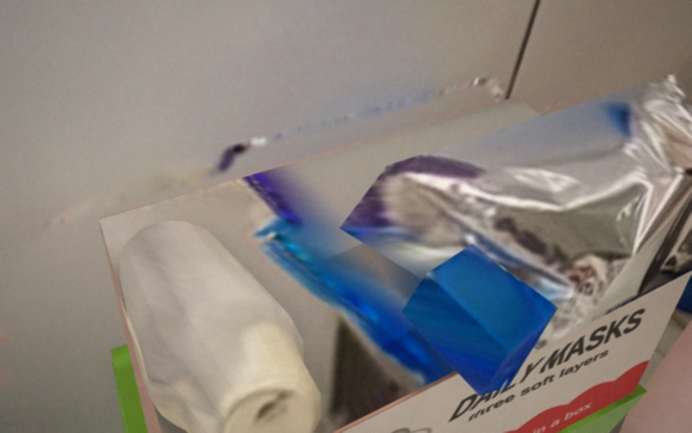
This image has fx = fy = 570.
Query: Would you say the white plastic bottle seen at (194, 290) sits under 6.3 cm away from the camera? Answer in JSON.
Result: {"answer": false}
Query: Length of the straight line joining the white plastic bottle seen at (194, 290) and the spot at (319, 278)? Answer in cm. Answer in JSON.
Result: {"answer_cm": 4.4}
Query: From the viewpoint of this shot, is the spot at (363, 366) under 9 cm away? Answer in JSON.
Result: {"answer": false}
Query: Need to know the nearer one: the spot at (259, 328) or the spot at (319, 278). Answer in JSON.
Result: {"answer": "spot at (259, 328)"}
Query: At what distance from the camera does the spot at (625, 158) appear? Answer in cm. Answer in JSON.
Result: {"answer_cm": 16.9}
Query: Is the spot at (253, 423) nearer to the camera than the spot at (234, 212), or the other way round? Answer in JSON.
Result: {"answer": "spot at (253, 423)"}
Query: Tell me the distance between the spot at (259, 328) and the spot at (625, 158). Answer in cm. Answer in JSON.
Result: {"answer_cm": 11.9}
Query: How far away from the viewer does the spot at (217, 391) sit? Answer in cm. Answer in JSON.
Result: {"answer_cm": 11.7}
